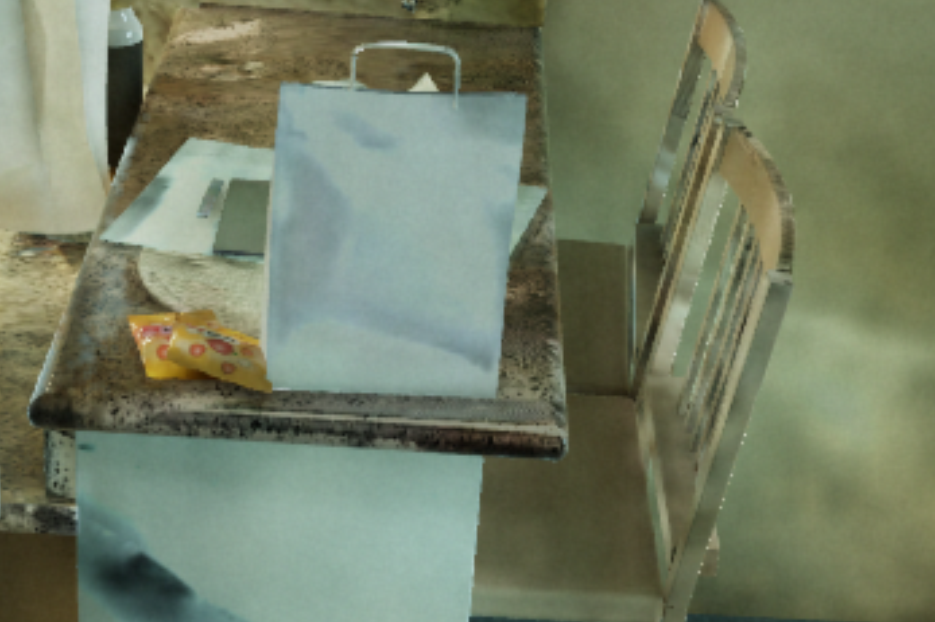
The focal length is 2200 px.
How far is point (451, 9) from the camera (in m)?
3.038
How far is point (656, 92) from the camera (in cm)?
312.1
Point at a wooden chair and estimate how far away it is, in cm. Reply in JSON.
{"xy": [548, 547], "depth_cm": 237.4}
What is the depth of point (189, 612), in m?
2.143
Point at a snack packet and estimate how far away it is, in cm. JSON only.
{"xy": [230, 359], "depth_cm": 206.2}
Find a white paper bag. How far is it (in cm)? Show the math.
Location: (348, 308)
Edges: (267, 209), (511, 231)
Span in pixels = √((511 - 267)² + (231 - 209)²) = 245 px
True span ≈ 22.1 cm
Depth = focal length × true span / span in pixels = 2200 × 22.1 / 245 = 198.4 cm
